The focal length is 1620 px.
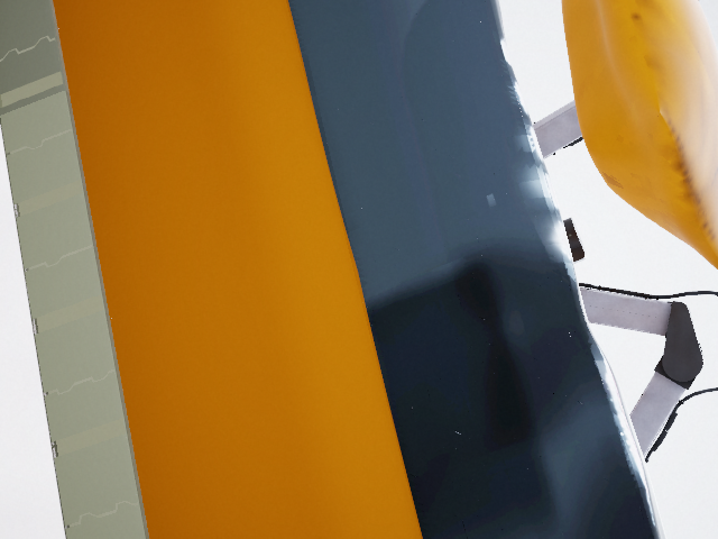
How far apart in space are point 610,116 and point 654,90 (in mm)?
126

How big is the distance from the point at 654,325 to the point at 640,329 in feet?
0.08

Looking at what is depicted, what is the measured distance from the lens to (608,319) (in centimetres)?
258.1

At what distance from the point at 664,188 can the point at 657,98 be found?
0.17 m

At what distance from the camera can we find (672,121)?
2030mm

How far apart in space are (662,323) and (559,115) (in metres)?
0.43

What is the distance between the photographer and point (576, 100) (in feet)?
7.40

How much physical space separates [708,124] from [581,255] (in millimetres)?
485

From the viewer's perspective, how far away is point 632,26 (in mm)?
2112

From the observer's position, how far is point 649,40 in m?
2.09

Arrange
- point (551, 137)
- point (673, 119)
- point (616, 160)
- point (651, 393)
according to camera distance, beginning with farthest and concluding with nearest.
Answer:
point (551, 137) → point (651, 393) → point (616, 160) → point (673, 119)

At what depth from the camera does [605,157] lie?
7.166 ft

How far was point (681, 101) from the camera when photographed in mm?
2063

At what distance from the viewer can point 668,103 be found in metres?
2.03

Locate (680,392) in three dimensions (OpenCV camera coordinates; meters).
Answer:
(0.505, 0.193, 2.545)

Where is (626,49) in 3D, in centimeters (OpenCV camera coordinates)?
(34.7, -28.4, 210.0)

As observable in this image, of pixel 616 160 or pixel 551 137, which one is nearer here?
pixel 616 160

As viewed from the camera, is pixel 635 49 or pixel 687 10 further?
pixel 687 10

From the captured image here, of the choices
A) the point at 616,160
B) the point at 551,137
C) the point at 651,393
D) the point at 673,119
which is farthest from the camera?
the point at 551,137

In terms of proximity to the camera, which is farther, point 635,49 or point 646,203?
point 646,203

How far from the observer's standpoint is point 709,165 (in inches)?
85.24

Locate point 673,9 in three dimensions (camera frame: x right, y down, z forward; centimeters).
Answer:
(42.3, -34.9, 217.9)

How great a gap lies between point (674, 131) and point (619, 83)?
0.12 m
